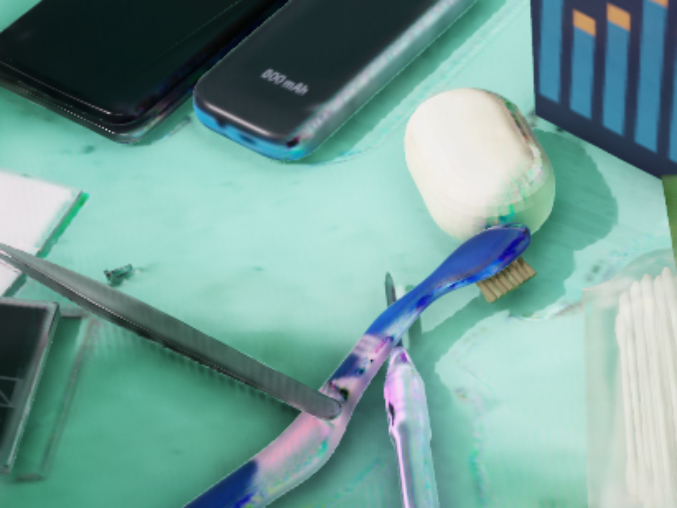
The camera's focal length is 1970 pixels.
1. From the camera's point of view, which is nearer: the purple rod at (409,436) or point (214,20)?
The purple rod at (409,436) is closer.
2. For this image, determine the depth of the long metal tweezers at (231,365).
Looks like 57.5 centimetres.
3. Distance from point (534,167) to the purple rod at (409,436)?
It comes to 10.4 centimetres.
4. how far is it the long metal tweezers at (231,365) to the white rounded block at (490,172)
I get 10.2 centimetres.
